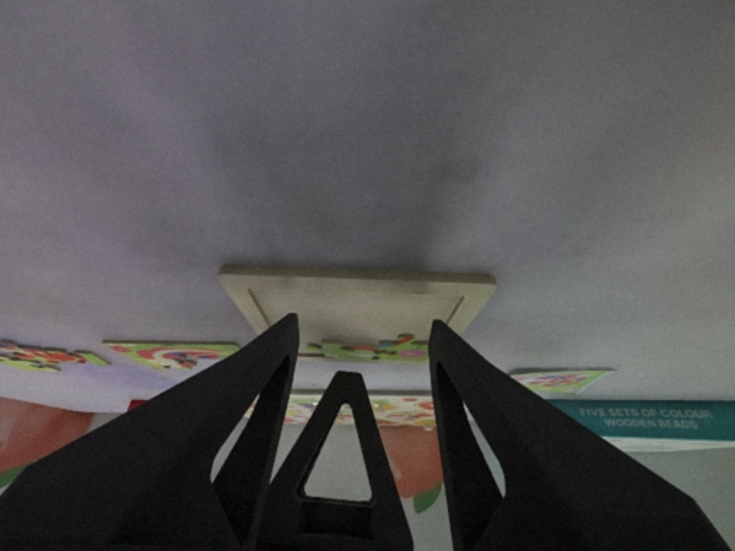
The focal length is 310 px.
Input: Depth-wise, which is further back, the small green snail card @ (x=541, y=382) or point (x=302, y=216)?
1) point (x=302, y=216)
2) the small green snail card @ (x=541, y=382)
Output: 2
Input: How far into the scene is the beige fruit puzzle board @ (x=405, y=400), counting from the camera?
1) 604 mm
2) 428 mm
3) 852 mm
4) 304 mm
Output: 4
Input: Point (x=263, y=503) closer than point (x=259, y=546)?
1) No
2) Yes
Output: 2
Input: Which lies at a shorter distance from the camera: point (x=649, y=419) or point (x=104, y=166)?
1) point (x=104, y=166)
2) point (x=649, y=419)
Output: 1
